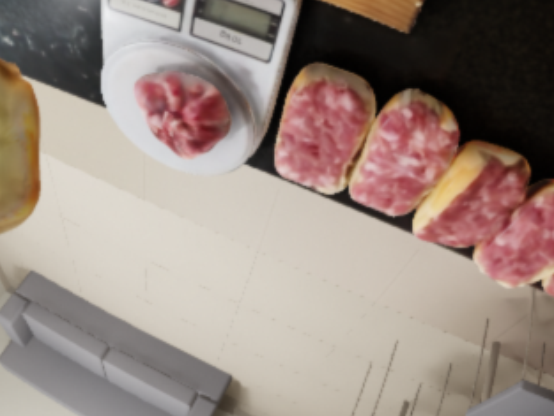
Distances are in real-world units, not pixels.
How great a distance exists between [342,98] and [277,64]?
56 millimetres

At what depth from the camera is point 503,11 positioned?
316 millimetres

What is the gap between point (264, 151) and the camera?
0.503 m

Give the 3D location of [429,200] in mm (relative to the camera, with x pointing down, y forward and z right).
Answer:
(-4, 424, 129)

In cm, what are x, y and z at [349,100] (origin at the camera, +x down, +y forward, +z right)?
(-7.9, 38.4, 5.7)

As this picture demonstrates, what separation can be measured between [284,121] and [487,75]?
0.168 m

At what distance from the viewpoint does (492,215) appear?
0.414 meters

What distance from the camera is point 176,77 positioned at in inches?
15.62

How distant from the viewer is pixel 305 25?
0.380 meters

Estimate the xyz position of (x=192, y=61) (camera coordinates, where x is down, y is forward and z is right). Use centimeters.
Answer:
(-11.8, 39.8, -6.6)

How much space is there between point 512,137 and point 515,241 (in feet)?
0.289

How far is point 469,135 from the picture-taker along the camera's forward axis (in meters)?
0.404

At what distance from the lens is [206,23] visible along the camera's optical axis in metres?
0.379

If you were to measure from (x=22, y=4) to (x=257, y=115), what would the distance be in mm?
277

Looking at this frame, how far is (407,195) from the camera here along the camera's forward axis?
436mm

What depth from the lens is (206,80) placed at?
1.345ft
